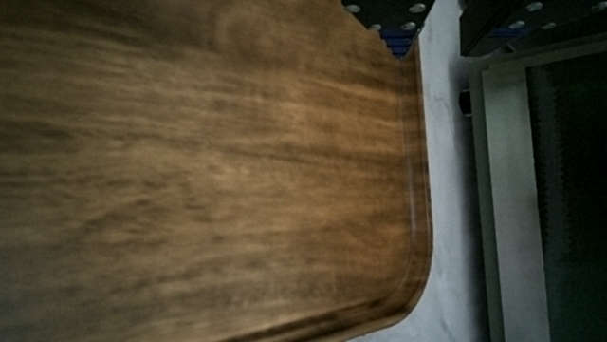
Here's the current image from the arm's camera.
**What distance is the spot at (335,218) from the camera at in centimeters? No need to be exact.**
32

**distance the spot at (127,302) and the spot at (335,218)
(in centimeters) No need to be exact.**
14

**Range to the spot at (280,309) in centimeters? No need to be exact.**
28

**Which object, the spot at (127,302) or the spot at (19,285), has more distance to the camera?**
spot at (127,302)

**Depth estimate for the spot at (147,188), please. (in centimeters) No need to be exact.**
23

**distance from camera to the spot at (41,149) in centimeters? No need to be exact.**
20

**Give the 3D distance separating the spot at (147,188) and the spot at (19,285). (in centimeters) No need to be exact.**
6

